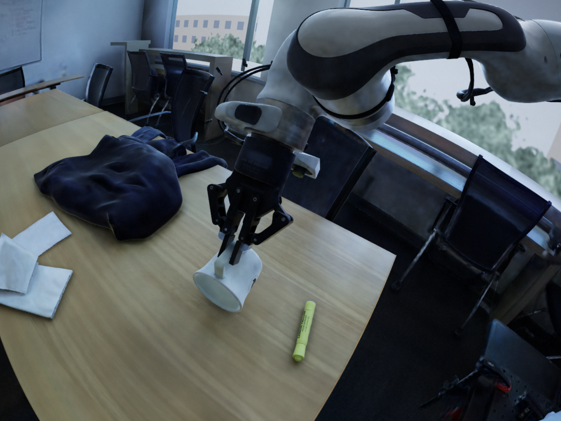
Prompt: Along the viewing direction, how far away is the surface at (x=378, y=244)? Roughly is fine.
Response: The surface at (x=378, y=244) sits about 188 cm away.

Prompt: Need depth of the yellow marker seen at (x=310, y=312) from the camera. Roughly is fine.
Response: Roughly 46 cm.

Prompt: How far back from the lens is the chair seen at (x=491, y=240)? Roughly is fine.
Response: Approximately 107 cm.

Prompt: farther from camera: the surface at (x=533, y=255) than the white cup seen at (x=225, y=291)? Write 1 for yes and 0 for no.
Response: 1

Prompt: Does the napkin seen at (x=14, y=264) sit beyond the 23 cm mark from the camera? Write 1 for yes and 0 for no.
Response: 1

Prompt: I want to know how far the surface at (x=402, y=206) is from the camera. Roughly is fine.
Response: That's 193 cm.

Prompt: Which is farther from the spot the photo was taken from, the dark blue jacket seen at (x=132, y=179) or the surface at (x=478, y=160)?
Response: The surface at (x=478, y=160) is further.

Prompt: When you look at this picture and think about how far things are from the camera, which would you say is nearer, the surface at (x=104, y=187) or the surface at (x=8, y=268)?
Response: The surface at (x=8, y=268), it seems.

